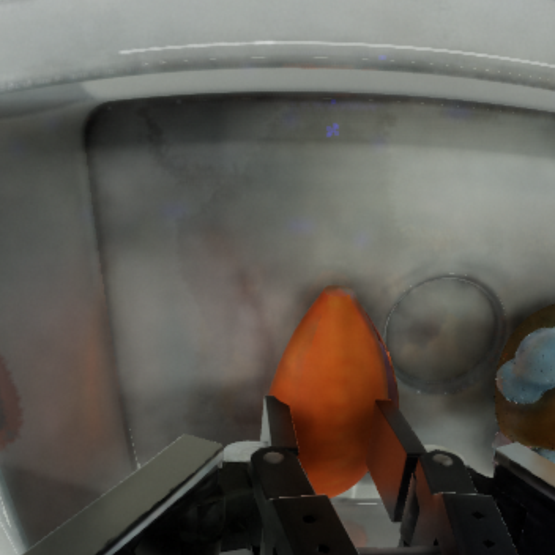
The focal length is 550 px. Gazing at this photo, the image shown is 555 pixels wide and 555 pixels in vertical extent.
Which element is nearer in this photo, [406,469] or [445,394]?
[406,469]

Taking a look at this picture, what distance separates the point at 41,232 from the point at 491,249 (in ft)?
0.402

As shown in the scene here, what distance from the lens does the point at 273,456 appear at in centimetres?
12.0

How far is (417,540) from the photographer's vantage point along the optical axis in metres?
0.113

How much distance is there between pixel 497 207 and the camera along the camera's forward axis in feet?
0.497

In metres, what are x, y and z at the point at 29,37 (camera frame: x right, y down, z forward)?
(-0.036, -0.038, 0.073)

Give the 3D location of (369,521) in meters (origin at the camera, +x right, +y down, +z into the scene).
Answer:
(0.035, 0.086, 0.185)

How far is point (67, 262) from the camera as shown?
0.137 metres

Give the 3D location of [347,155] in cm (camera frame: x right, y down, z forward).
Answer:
(1.9, -3.3, 14.7)

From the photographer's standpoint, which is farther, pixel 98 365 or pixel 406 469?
pixel 98 365

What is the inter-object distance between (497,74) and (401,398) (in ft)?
0.397

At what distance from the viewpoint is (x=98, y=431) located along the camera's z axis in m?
0.156

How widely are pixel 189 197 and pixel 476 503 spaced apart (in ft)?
0.346

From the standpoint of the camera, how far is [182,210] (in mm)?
152

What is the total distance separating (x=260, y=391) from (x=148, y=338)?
39 millimetres

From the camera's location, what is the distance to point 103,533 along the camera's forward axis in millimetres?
81

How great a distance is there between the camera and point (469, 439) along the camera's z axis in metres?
0.181

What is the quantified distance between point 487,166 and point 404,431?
7.7 centimetres

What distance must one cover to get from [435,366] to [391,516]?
0.055m

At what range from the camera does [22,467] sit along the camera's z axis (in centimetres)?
11.4
